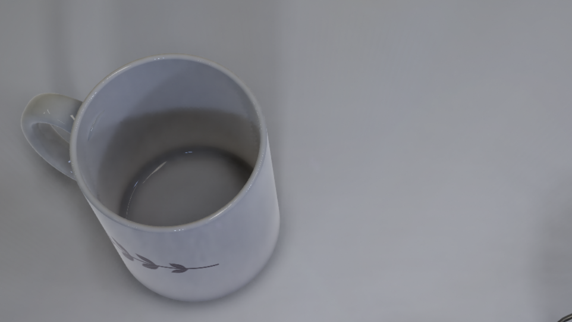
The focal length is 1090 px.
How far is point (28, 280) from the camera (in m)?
0.527
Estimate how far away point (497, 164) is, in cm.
54.5
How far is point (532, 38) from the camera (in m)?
0.570
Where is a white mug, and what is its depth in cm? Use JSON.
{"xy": [170, 177], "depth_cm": 53.8}
